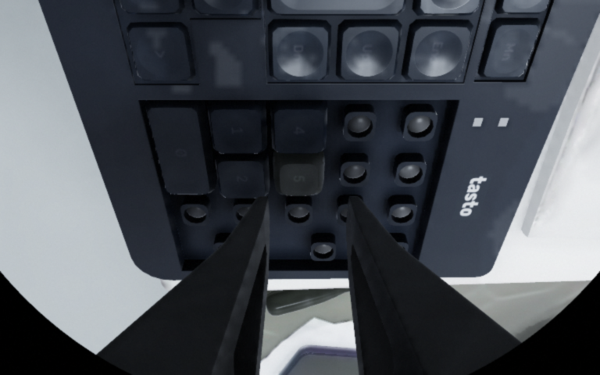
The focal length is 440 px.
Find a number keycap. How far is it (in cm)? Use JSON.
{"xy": [294, 123], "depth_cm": 13.6}
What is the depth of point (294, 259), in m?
0.19
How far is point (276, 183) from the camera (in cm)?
15.3
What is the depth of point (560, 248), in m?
0.20
